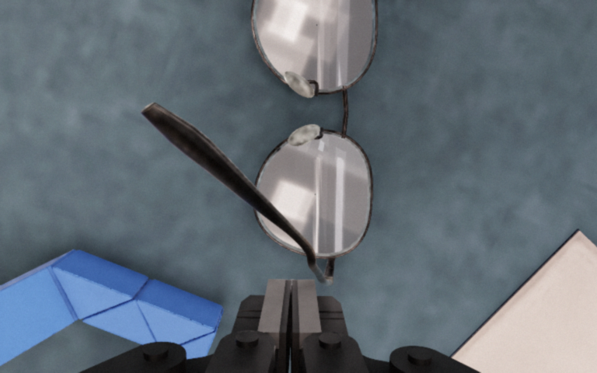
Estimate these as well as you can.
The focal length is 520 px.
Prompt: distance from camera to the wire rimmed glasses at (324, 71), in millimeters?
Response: Close to 208 millimeters.

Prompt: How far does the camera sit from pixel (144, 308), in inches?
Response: I'd say 7.9 inches.

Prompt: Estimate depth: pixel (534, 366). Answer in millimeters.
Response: Depth: 230 millimeters.

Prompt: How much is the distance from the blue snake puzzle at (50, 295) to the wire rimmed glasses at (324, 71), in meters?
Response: I'd say 0.136 meters.

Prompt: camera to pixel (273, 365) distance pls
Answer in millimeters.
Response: Approximately 109 millimeters.

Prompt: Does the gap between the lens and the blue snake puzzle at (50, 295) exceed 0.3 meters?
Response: no

